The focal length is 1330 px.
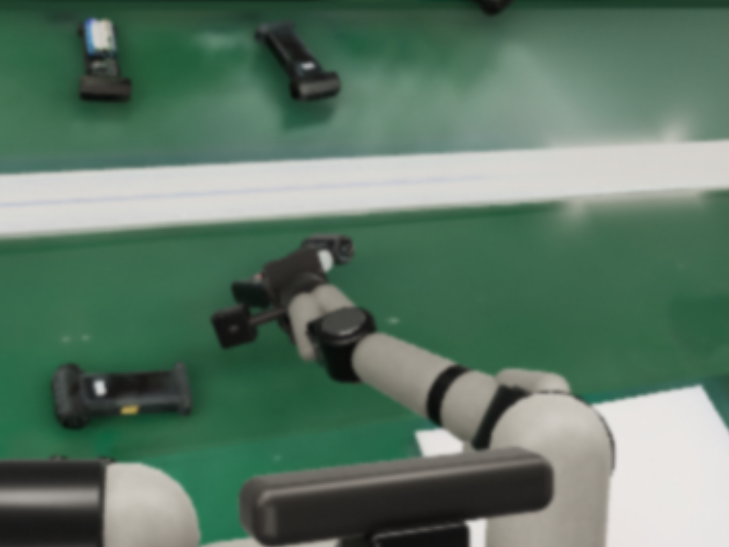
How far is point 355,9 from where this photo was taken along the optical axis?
217.6 centimetres

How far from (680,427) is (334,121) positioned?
67.4 centimetres

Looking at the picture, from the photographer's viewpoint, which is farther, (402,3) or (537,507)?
(402,3)

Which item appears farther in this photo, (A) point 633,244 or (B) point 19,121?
(A) point 633,244

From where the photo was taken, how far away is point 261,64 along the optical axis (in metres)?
2.026

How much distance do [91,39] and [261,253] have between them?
41.8cm

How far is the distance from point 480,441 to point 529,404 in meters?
0.264

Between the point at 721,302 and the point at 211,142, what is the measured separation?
77.7cm

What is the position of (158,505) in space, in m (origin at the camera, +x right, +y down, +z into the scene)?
(-0.112, 0.126, 0.725)

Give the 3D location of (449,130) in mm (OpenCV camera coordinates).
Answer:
(130, -220, 2041)

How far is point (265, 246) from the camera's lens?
178.4cm

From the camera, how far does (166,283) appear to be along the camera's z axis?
1.699 meters

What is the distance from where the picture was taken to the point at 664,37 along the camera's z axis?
2359 mm

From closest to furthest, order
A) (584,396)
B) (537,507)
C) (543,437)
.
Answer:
(537,507), (543,437), (584,396)

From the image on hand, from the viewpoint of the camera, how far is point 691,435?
68.16 inches

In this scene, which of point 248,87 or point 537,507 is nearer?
point 537,507

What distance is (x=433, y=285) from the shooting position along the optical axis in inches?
71.57

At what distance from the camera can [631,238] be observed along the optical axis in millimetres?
1987

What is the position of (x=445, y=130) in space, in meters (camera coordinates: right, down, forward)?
(0.124, -0.219, 2.038)

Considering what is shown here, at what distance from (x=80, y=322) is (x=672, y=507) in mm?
764

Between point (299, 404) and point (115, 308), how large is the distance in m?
0.258

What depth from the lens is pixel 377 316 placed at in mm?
1755

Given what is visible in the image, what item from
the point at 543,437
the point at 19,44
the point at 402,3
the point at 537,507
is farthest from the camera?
the point at 402,3
